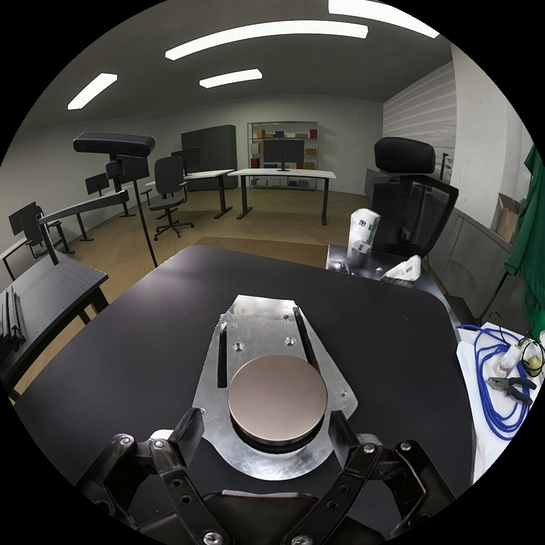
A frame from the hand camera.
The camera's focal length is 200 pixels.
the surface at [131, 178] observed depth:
869 mm
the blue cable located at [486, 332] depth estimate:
265 mm
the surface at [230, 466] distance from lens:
138 mm
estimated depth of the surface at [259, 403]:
89 mm
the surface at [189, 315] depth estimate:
331 mm
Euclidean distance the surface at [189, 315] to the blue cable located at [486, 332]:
663 mm
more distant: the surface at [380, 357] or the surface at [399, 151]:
the surface at [399, 151]
